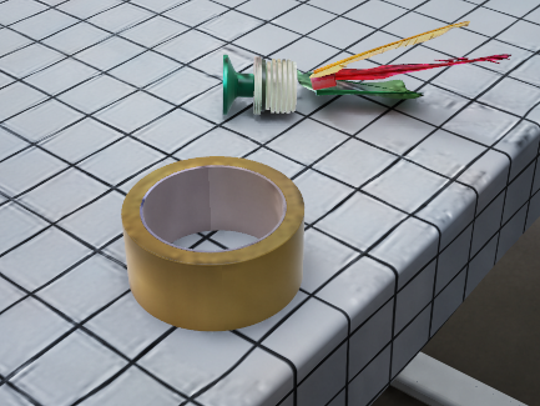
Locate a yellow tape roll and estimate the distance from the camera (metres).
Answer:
[218, 203], 0.559 metres

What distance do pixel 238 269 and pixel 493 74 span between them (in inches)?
13.05

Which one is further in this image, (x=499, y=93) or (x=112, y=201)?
(x=499, y=93)

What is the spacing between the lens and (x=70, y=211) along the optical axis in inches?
23.08

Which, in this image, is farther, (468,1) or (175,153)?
(468,1)

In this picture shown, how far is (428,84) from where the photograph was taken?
71.2cm

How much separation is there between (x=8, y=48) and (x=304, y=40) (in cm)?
22.9

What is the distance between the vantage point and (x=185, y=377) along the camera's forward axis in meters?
0.477

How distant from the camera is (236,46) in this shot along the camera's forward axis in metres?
0.759

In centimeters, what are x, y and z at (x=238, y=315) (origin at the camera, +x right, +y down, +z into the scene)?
(-1.6, 5.7, 49.8)

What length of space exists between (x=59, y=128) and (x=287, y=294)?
0.769ft

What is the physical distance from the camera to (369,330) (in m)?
0.542

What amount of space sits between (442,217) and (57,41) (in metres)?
0.352

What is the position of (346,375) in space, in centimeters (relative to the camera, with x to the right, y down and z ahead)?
(4.2, 9.6, 53.9)

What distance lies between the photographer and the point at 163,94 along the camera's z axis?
69.9 cm

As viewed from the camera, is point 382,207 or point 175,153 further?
point 175,153

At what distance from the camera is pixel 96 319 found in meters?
0.511

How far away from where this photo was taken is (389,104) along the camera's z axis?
688mm
